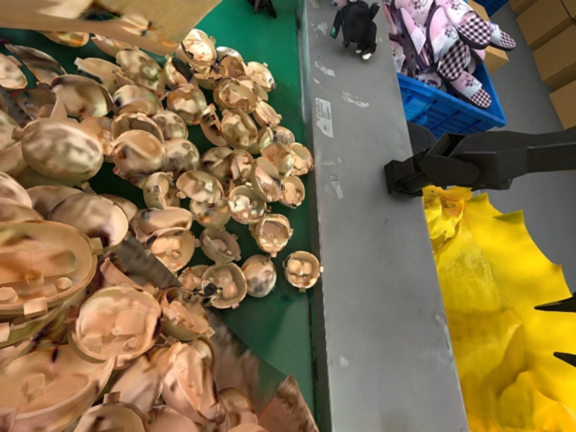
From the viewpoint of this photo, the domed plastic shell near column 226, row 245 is 31.4 centimeters away.
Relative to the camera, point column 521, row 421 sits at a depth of 63.0 centimeters.
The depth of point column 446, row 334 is 38.7 centimeters.
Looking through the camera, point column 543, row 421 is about 58.5 centimeters away.
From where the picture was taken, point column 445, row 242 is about 79.3 centimeters away.
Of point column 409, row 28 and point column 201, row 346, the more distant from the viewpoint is point column 409, row 28.
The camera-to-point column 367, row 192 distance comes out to 41.0 centimeters.
